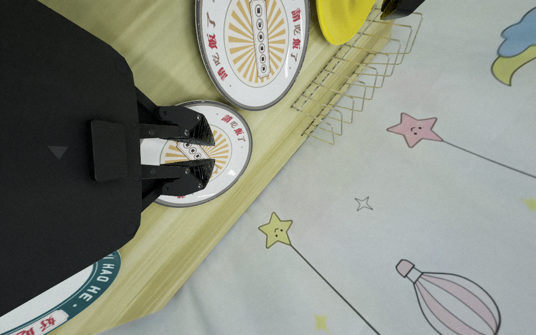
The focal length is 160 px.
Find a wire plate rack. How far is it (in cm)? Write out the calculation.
Location: (373, 53)
Edges: (335, 52), (378, 88)
Size in pixels = √((378 - 335)² + (88 - 52)²) = 56 px
Physical size ≈ 13.3 cm
Depth = focal length × physical size / size in pixels = 160 × 13.3 / 56 = 38.0 cm
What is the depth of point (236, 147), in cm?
28.5
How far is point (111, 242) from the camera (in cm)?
6.1
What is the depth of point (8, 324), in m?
0.190
